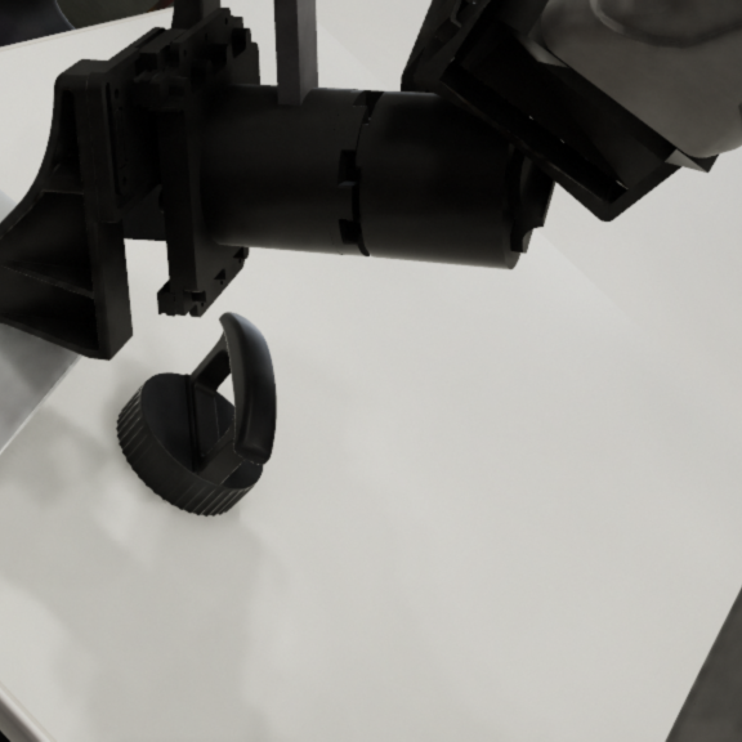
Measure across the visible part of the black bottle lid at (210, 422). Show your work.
Actual size ≈ 7.8 cm
Edges: (147, 486), (271, 362)
Apparent size = √((271 − 147)² + (486 − 362)²) = 175 px
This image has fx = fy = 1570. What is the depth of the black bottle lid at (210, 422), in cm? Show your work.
Distance = focal length × actual size ÷ apparent size = 1570 × 7.8 ÷ 175 = 70.0 cm
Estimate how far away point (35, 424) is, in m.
0.68
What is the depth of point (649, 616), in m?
0.89
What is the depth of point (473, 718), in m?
0.72
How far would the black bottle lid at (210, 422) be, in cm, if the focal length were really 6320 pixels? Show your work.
Distance = focal length × actual size ÷ apparent size = 6320 × 7.8 ÷ 175 = 281.7 cm
